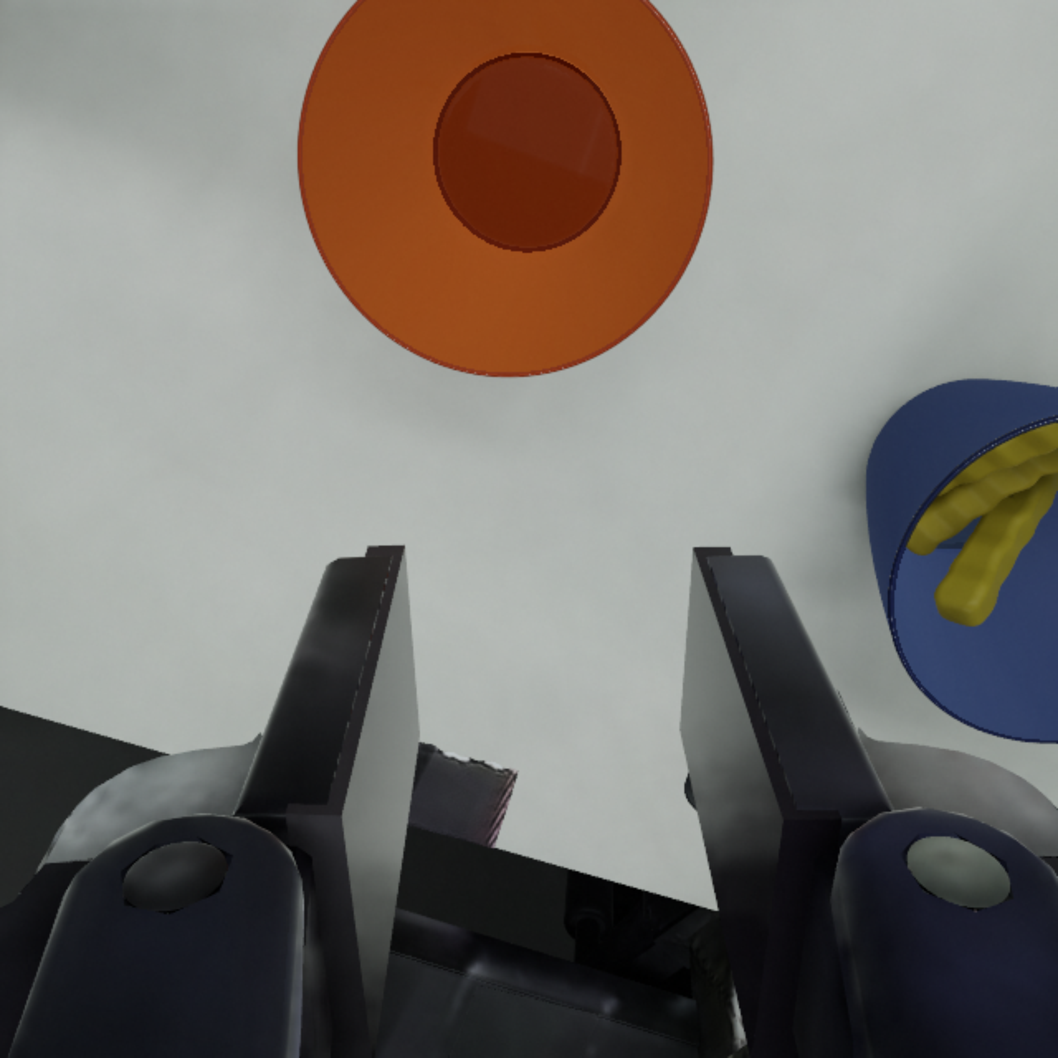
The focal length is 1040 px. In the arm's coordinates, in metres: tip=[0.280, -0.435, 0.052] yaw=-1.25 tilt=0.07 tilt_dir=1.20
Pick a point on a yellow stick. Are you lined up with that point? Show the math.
Yellow stick: at (1005, 524)
Spot straight below the gripper: (573, 348)
Error right in the picture ≈ 0.112 m
Error up in the picture ≈ -0.054 m
Picture right, in the arm's axes = (cos(yaw), sin(yaw)) = (cos(-1.25), sin(-1.25)) = (0.315, -0.949)
Picture up, in the arm's axes = (-sin(yaw), cos(yaw)) = (0.949, 0.315)
Move = error right × picture right + error up × picture up = 0.112 × (0.315, -0.949) + (-0.054) × (0.949, 0.315) = (-0.016, -0.123) m
New position = tip + move = (0.280, -0.435) + (-0.016, -0.123) = (0.264, -0.558) m
Distance to move = √((-0.016)² + (-0.123)²) = 0.124 m
Lined up (within 0.02 m)? 0.124 ≥ 0.02, so no
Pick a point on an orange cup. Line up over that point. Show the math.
Orange cup: at (508, 177)
Spot straight below the gripper: (573, 348)
Error right in the picture ≈ -0.019 m
Error up in the picture ≈ 0.029 m
Picture right, in the arm's axes = (cos(yaw), sin(yaw)) = (cos(-1.25), sin(-1.25)) = (0.315, -0.949)
Picture up, in the arm's axes = (-sin(yaw), cos(yaw)) = (0.949, 0.315)
Move = error right × picture right + error up × picture up = -0.019 × (0.315, -0.949) + 0.029 × (0.949, 0.315) = (0.022, 0.027) m
New position = tip + move = (0.280, -0.435) + (0.022, 0.027) = (0.302, -0.408) m
Distance to move = √(0.022² + 0.027²) = 0.035 m
Lined up before the move (within 0.02 m)? 0.035 ≥ 0.02, so no
